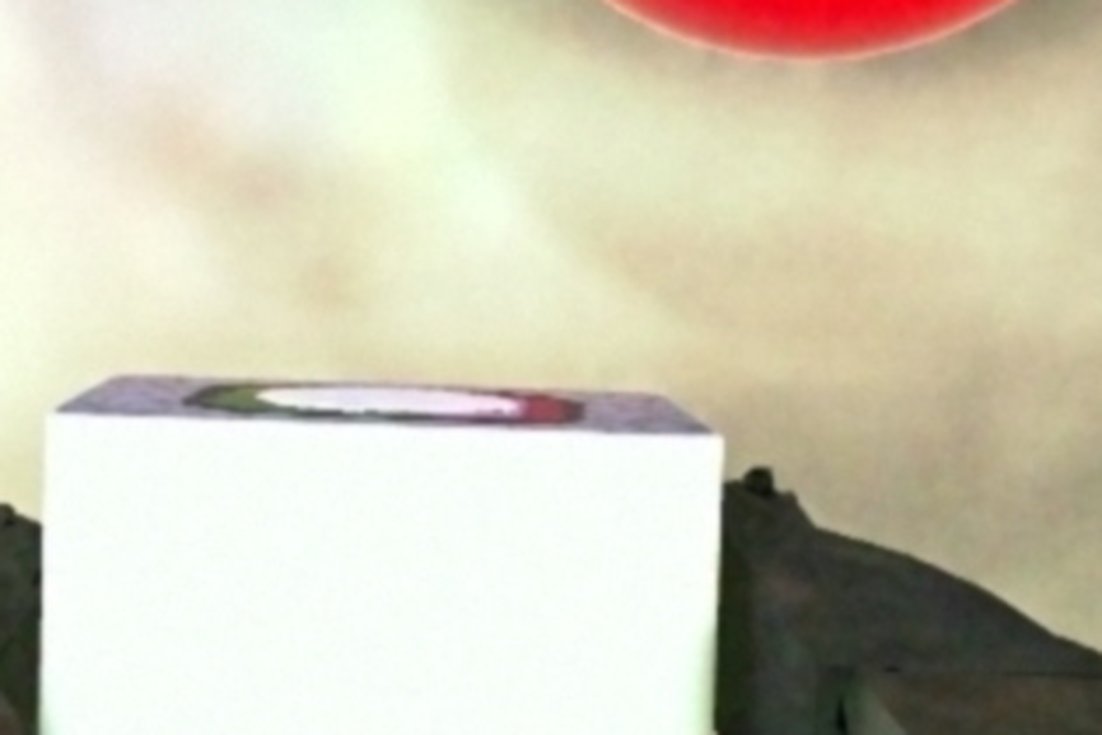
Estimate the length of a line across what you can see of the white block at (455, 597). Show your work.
Actual span: about 3.6 cm
Edges: (42, 583), (717, 606)
Apparent span = sqrt((717 - 42)^2 + (606 - 583)^2) = 675 px
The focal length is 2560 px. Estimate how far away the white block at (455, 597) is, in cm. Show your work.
Distance = focal length * actual span / apparent span = 2560 * 3.6 / 675 = 13.7 cm
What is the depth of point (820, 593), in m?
0.140
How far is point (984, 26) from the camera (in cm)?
20.1
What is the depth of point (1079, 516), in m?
0.204
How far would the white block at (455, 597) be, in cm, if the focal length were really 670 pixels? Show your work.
Distance = focal length * actual span / apparent span = 670 * 3.6 / 675 = 3.6 cm
